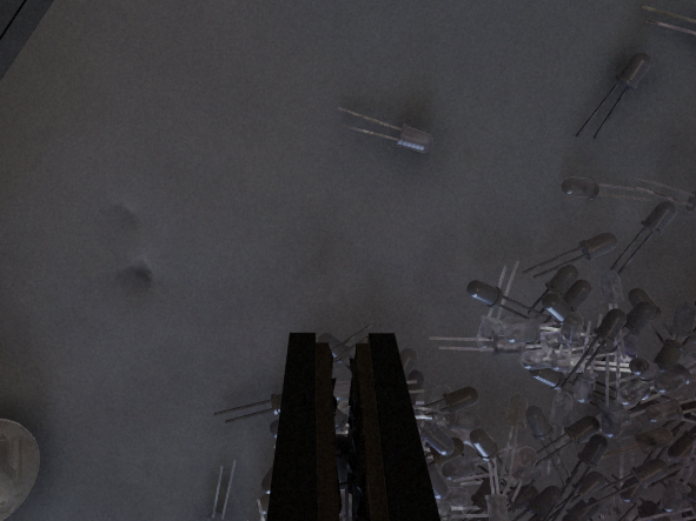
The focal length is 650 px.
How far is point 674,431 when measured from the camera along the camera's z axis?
18.4 cm

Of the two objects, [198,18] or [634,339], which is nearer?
[198,18]

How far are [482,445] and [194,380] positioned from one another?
7.7 centimetres

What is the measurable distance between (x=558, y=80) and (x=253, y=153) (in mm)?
79

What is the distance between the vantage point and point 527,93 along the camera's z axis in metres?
0.166

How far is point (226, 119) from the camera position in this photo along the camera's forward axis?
16.0 cm

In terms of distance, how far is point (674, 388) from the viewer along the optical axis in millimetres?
169

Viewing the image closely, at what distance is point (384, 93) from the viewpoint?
16.2cm

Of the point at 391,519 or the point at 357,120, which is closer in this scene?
the point at 391,519

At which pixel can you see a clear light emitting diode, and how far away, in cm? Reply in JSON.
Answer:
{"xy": [608, 425], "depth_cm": 17.4}

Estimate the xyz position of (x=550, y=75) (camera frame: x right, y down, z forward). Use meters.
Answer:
(0.051, -0.047, 0.165)

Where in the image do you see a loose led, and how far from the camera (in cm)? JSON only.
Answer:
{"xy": [643, 64], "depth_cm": 16.0}

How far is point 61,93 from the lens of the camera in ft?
0.507

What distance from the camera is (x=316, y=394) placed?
0.301 ft

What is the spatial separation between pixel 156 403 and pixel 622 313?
124 millimetres

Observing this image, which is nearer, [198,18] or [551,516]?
[198,18]

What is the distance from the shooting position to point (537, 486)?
0.624ft

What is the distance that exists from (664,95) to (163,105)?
0.127 m

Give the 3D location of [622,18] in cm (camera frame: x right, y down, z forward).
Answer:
(6.8, -6.0, 16.4)
